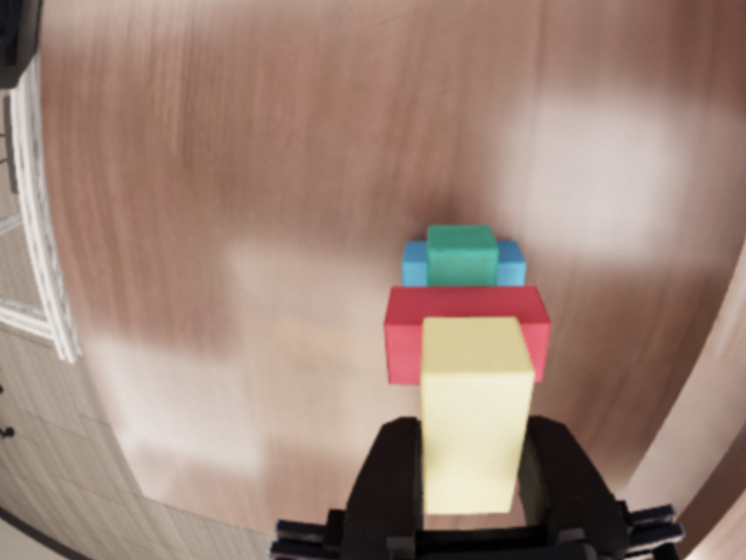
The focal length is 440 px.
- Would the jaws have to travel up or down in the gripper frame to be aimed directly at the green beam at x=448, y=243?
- Up
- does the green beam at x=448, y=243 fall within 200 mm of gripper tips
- Yep
